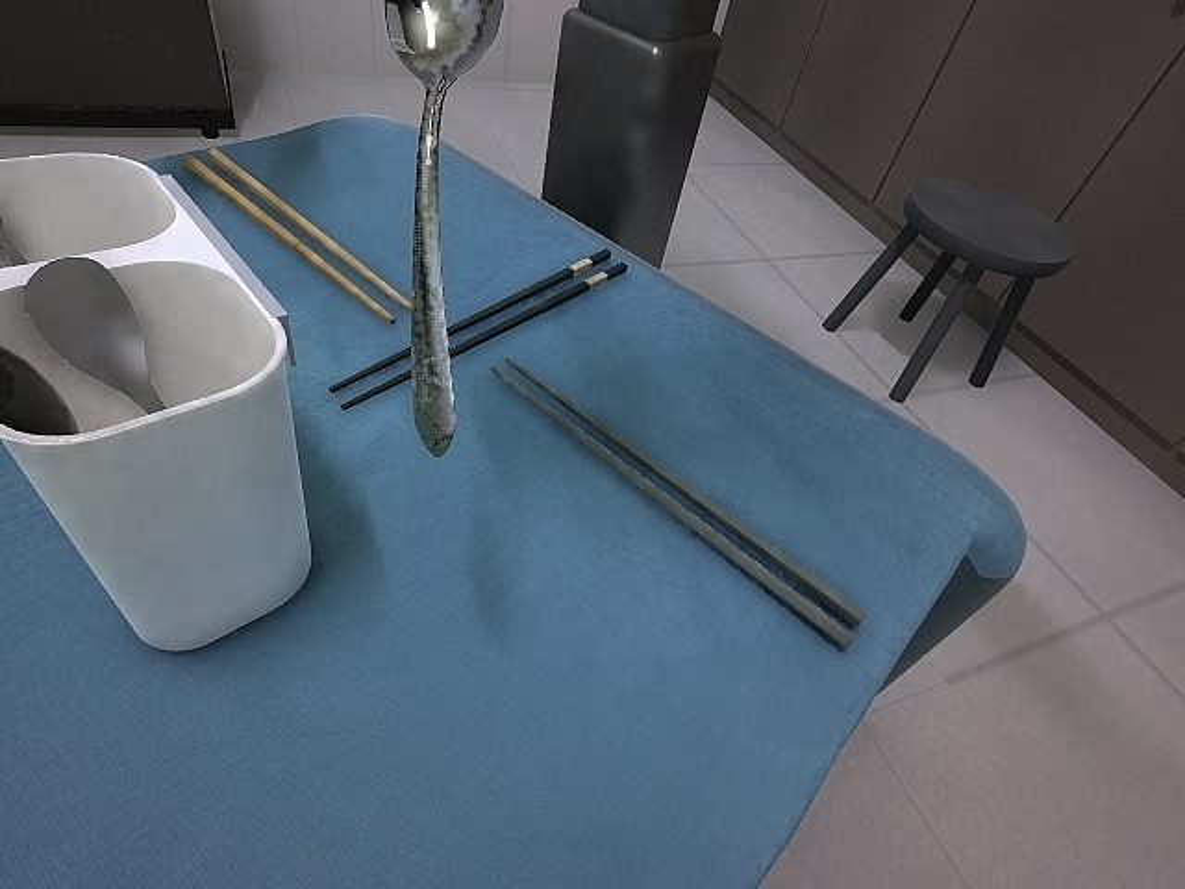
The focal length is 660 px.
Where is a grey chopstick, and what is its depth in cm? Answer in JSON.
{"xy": [837, 602], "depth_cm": 31.8}
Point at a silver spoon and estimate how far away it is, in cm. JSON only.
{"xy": [69, 321], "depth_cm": 21.0}
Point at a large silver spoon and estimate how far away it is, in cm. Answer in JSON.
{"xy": [430, 25], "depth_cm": 20.6}
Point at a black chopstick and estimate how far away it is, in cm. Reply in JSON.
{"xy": [530, 313], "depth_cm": 43.6}
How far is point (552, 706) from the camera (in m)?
0.27
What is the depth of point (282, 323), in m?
0.22
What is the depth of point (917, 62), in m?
1.62
